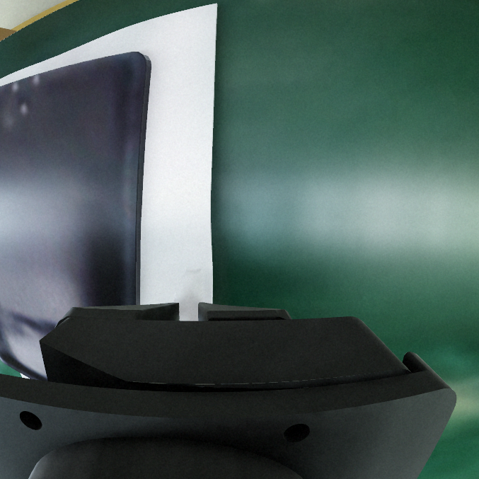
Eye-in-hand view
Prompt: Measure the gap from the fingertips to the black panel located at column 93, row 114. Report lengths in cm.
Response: 10.4

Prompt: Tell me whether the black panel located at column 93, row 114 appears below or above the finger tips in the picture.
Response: above

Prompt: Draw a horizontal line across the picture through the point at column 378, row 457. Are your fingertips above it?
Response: yes

